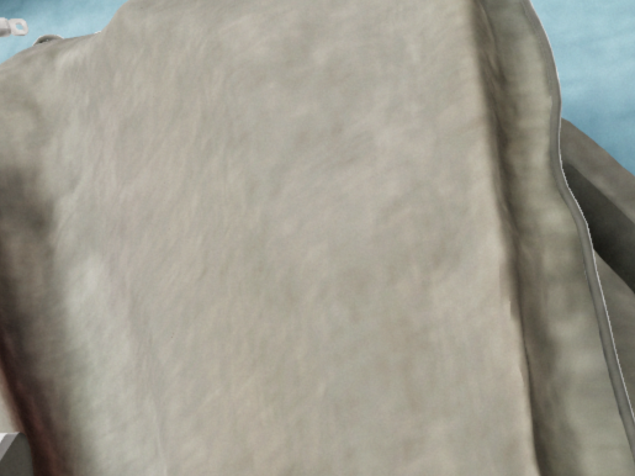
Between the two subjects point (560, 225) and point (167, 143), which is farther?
point (167, 143)

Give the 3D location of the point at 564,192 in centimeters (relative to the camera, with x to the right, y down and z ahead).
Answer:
(3.5, -0.6, 15.4)

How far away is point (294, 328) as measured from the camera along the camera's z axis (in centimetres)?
15.8

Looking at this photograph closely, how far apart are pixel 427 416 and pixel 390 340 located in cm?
1.2

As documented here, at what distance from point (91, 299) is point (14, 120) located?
5.5 centimetres

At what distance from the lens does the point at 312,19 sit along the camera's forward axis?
18.3 centimetres

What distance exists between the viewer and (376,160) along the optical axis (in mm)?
158

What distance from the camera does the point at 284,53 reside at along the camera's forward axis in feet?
0.60

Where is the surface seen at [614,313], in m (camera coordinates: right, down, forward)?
(0.054, 0.014, 0.199)

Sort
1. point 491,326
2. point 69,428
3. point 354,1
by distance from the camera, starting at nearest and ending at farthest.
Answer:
point 491,326 → point 354,1 → point 69,428

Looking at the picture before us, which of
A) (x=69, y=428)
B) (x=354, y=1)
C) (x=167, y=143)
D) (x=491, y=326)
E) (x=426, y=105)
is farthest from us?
(x=69, y=428)

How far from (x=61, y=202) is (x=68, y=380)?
0.04 m

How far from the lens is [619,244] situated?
227 mm

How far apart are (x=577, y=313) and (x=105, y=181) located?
0.13 meters

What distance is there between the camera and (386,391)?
142 mm

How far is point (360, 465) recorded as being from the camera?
140mm

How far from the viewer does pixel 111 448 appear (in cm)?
23.5

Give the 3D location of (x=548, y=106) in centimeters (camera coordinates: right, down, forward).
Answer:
(3.4, -1.9, 16.3)

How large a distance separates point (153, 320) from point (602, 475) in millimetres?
102

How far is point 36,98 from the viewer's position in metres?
0.27

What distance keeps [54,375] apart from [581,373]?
0.15 meters

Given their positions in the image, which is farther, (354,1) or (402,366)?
(354,1)

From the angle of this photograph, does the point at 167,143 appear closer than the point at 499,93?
No
